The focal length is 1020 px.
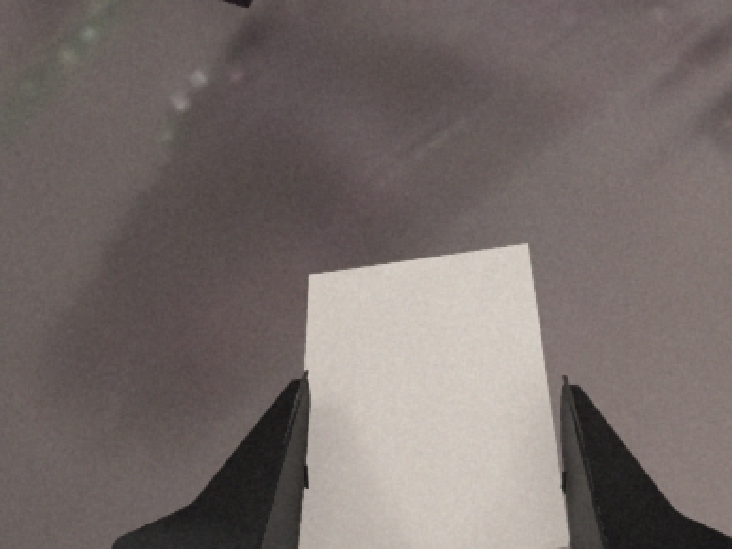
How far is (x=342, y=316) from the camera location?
130mm

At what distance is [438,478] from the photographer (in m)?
0.11

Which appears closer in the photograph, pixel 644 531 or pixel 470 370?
pixel 644 531

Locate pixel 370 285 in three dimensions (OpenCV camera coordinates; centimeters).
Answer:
(0.1, 0.2, 13.3)

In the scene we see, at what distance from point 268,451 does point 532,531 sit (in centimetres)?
3.0

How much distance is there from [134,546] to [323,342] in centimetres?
4.6

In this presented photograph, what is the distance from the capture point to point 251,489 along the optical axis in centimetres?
9.3

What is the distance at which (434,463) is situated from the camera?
11.4cm

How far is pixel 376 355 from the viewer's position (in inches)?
4.91

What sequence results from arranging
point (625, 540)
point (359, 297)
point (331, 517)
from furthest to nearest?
point (359, 297)
point (331, 517)
point (625, 540)

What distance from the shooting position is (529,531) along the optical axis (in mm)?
107

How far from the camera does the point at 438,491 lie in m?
0.11

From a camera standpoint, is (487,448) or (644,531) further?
(487,448)

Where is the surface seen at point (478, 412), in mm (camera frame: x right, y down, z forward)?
(13, 16, 118)

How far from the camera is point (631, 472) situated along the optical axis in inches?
3.73

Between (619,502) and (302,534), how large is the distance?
0.04m

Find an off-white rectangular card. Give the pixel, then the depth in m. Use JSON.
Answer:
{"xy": [429, 483], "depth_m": 0.112}

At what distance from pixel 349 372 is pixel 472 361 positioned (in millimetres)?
15
